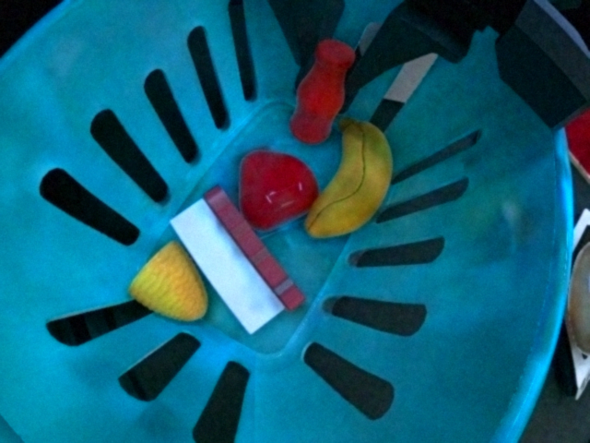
How far into the scene is the yellow toy food at 171,287, counting from the camera? Answer: 0.124 m from the camera.
What's the distance to the point at 266,347 from the camera position? Answer: The point at 266,347 sits about 0.154 m away.
How much distance separates the camera from the red toy fruit at 265,193? Answer: 0.158 m from the camera.
I need to know which of the red container at 312,125 and the white rectangular block at 242,287 is farther from the camera. Answer: The red container is deeper.
